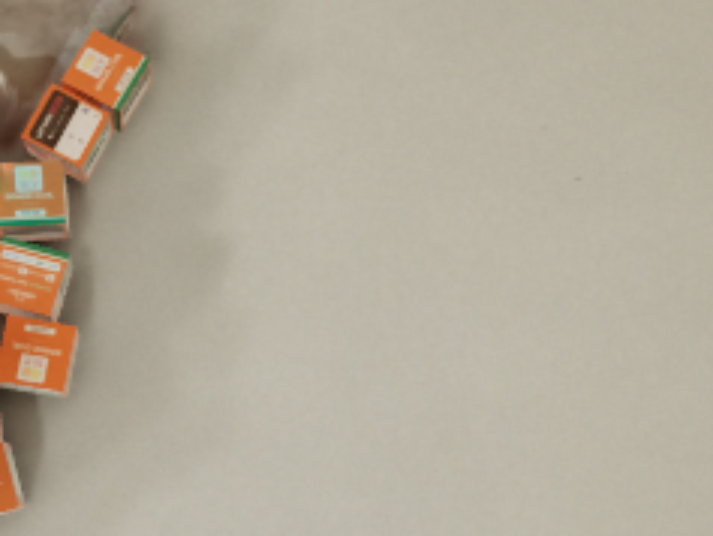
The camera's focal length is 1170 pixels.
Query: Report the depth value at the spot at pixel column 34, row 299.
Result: Close to 33.7 inches.
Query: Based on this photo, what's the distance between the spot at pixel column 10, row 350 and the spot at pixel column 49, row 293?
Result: 1.9 inches
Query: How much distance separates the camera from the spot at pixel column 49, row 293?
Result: Around 33.8 inches.
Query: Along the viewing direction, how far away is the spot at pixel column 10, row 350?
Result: That's 33.3 inches.
